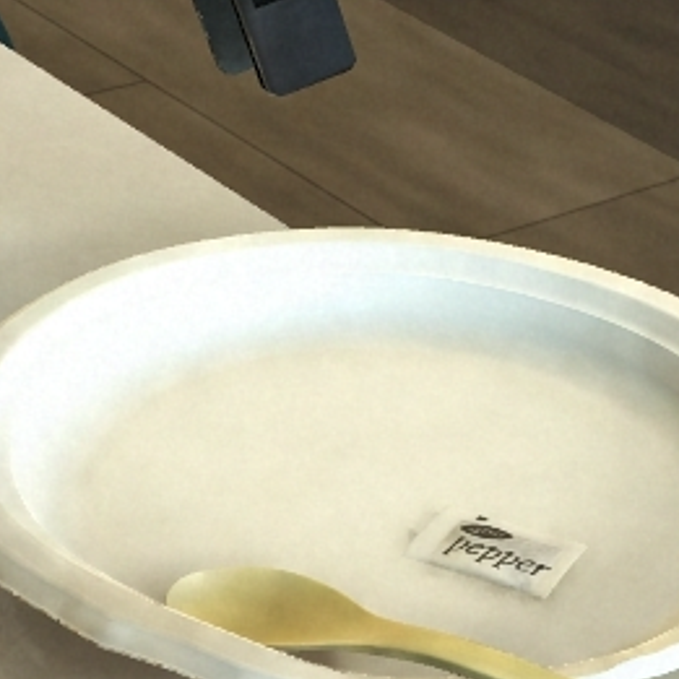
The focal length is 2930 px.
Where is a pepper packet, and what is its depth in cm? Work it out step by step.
Pixel: (472, 552)
Edge pixels: (421, 529), (565, 572)
Span in pixels = √((565 − 421)² + (572 − 529)²) = 150 px
True span ≈ 3.8 cm
Distance = focal length × true span ÷ span in pixels = 2930 × 3.8 ÷ 150 = 74.2 cm
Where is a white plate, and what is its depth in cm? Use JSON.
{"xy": [313, 466], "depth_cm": 73.7}
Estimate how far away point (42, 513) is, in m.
0.697
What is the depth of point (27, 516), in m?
0.672
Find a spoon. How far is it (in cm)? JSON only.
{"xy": [303, 620], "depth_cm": 66.7}
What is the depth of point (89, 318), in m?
0.756
